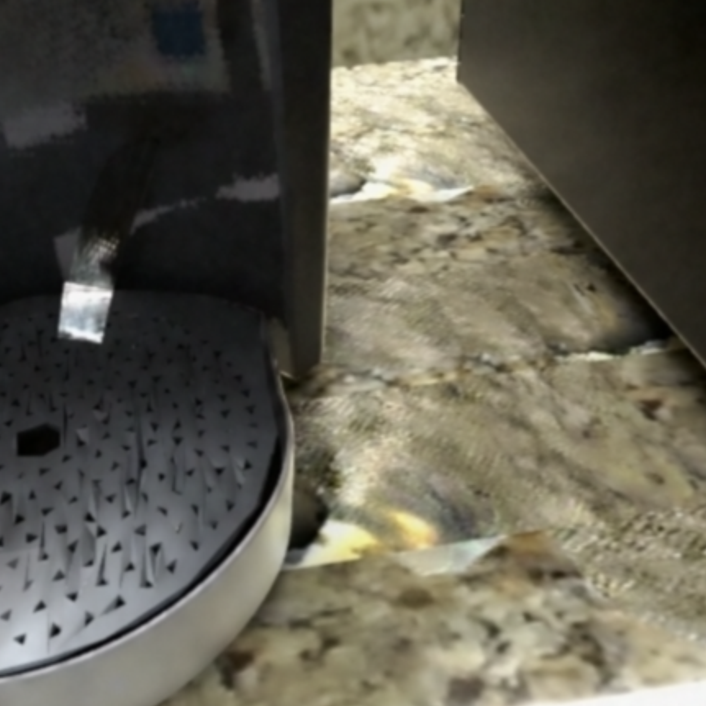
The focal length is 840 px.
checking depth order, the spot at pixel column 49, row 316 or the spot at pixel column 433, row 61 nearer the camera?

spot at pixel column 49, row 316

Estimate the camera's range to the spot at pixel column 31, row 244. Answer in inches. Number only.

9.1

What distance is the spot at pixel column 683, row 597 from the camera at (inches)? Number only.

7.8

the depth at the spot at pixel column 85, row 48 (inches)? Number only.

7.9

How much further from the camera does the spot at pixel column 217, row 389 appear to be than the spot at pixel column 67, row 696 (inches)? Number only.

2.0

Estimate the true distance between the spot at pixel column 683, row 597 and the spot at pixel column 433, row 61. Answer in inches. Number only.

14.2

